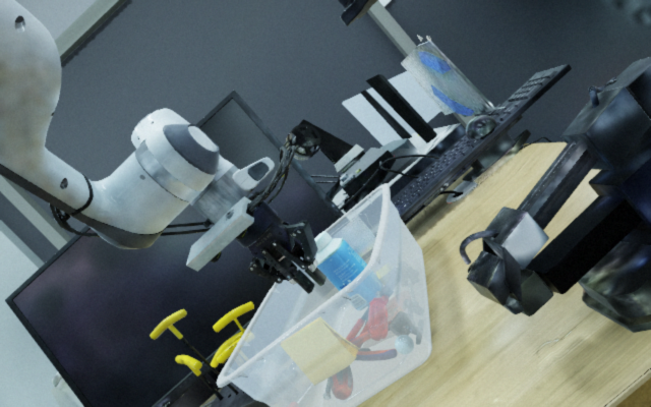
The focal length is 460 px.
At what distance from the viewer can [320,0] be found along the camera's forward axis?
87.09 inches

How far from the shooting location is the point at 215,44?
2.221 metres

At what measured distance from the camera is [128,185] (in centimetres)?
55.8

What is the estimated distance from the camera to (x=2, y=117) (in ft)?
1.321

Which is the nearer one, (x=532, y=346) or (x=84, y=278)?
(x=532, y=346)

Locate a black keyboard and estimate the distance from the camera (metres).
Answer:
[521, 101], 0.902 metres

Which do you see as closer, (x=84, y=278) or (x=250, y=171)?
(x=250, y=171)

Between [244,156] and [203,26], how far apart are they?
1469mm

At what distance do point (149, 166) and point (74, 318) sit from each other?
678mm

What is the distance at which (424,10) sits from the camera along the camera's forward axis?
223.1 centimetres

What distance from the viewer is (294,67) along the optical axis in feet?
7.362

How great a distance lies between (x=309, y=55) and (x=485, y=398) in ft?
6.704

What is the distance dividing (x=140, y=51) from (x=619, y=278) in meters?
2.307

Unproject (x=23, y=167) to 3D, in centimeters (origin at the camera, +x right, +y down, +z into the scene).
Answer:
(-30.1, -3.6, 45.7)

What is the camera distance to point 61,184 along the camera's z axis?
1.659 feet

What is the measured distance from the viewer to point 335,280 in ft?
2.653

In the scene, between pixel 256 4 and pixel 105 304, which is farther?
pixel 256 4

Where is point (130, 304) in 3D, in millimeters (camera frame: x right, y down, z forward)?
(-438, 227, 1029)

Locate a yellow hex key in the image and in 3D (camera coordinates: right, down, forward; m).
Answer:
(155, 334), at (-0.299, 0.229, 0.803)
